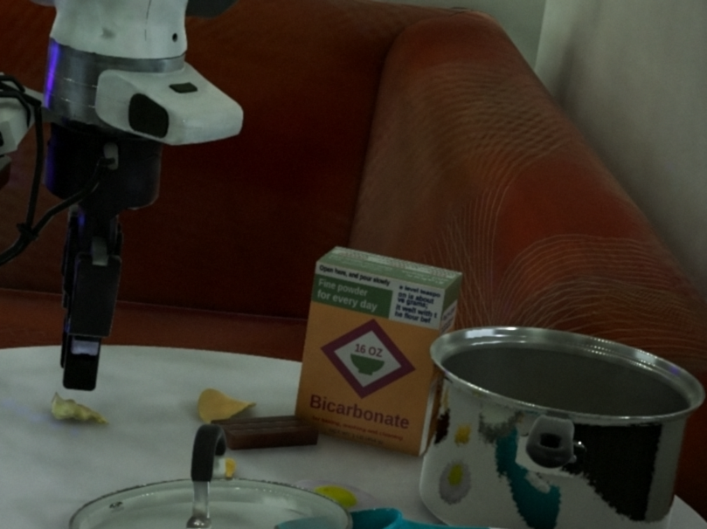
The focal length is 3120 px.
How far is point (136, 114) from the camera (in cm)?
195.4
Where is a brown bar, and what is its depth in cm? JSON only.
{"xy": [289, 431], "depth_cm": 207.3}
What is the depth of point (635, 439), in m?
1.92
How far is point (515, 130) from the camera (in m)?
2.81
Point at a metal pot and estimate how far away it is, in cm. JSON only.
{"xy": [513, 402], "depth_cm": 191.1}
